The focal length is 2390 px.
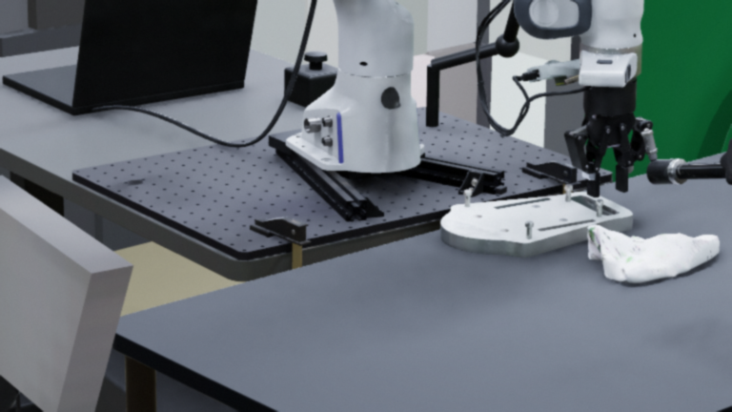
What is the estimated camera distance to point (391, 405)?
9.129ft

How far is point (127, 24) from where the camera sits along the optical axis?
3.925 m

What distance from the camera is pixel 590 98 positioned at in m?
3.376

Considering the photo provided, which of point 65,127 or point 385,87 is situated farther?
point 65,127

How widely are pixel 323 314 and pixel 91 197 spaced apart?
2.046ft

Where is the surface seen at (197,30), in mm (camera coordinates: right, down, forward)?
(-283, -294, 4021)

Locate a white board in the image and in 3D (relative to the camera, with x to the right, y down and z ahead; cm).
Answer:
(504, 225), at (19.4, 2.7, 335.0)

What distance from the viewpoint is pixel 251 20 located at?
160.58 inches

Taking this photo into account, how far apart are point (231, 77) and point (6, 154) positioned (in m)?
0.510

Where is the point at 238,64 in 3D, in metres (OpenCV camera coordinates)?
(-0.219, -0.243, 4.113)

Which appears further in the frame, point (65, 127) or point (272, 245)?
point (65, 127)

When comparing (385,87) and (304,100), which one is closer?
(385,87)

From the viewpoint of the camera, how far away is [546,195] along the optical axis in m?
3.573

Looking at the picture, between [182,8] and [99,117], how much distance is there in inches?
9.01

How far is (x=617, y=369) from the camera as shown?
2.900 metres

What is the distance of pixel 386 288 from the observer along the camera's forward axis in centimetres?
316.1

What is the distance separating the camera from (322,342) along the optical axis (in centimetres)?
297.0

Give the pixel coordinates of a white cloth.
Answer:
(676, 248)

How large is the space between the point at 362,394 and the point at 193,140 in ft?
3.609
